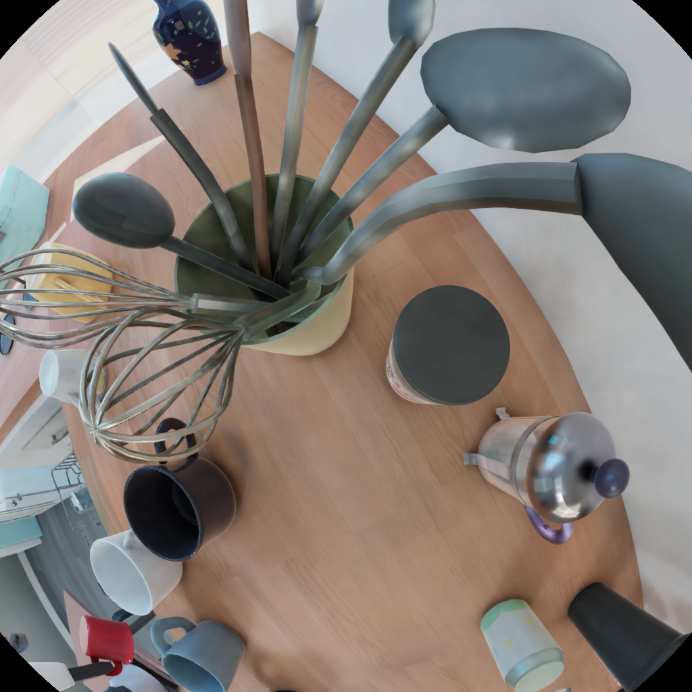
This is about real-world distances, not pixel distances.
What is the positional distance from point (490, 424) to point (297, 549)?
9.69 inches

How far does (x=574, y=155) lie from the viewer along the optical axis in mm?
151

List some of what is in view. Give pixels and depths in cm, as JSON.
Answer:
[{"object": "grey-blue spoon", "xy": [403, 21], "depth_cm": 8.7}, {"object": "blue-grey spoon", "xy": [586, 92], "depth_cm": 5.4}, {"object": "dark grey utensil", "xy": [627, 192], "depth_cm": 3.2}, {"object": "blue-grey mug", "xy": [204, 643], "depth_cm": 21.6}, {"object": "metal whisk", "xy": [262, 319], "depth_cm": 18.1}, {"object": "french press", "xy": [555, 480], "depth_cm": 13.8}]

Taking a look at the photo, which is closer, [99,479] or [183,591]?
[183,591]

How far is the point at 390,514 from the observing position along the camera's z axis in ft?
0.92

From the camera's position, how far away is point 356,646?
0.25 metres

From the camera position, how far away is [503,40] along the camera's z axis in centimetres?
6.3

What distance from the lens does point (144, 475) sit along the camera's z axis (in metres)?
0.24

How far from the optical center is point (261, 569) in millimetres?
281

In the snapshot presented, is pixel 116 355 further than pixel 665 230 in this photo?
Yes

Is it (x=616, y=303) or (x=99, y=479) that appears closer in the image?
(x=616, y=303)

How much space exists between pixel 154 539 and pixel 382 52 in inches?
23.41

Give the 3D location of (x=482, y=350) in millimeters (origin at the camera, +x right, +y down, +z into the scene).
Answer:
(76, 2, 161)

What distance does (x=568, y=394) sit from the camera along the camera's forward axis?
0.924 feet

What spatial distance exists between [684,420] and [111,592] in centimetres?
61.7

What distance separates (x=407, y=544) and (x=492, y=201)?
32.3 cm

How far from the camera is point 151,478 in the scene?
260mm

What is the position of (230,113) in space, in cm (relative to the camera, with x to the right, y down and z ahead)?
(-20.2, -40.6, 40.7)
